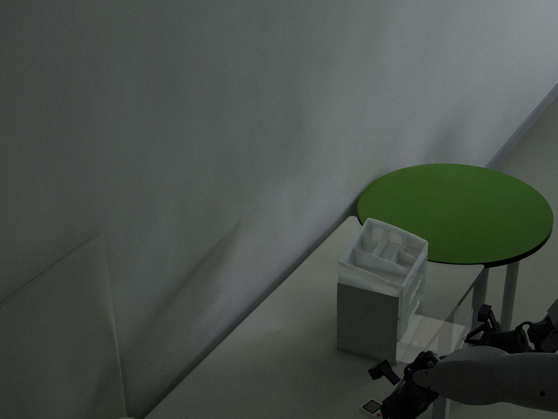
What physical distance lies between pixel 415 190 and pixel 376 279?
2.913ft

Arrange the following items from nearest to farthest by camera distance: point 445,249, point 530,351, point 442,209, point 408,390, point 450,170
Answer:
point 408,390 → point 530,351 → point 445,249 → point 442,209 → point 450,170

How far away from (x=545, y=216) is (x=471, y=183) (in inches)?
11.20

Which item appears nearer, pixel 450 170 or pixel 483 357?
pixel 483 357

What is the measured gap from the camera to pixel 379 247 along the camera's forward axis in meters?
2.43

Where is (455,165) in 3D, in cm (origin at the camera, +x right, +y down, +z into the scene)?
(59.4, -14.6, 326.7)

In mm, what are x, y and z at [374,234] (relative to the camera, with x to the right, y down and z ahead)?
(246, 65, 2498)

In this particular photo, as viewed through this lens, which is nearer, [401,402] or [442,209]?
[401,402]

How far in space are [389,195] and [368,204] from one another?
85 millimetres

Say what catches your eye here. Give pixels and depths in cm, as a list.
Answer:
- white plastic organizer (390,303): 231.3 cm

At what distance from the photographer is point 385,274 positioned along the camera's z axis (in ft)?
7.79

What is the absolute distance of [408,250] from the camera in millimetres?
2462

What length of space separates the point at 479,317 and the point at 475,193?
2.771 ft

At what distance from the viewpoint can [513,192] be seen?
310.6 cm

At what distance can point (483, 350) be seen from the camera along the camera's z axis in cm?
186.8

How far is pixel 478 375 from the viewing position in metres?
1.82

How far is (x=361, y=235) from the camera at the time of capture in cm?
244.6

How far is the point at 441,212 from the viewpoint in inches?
118.59
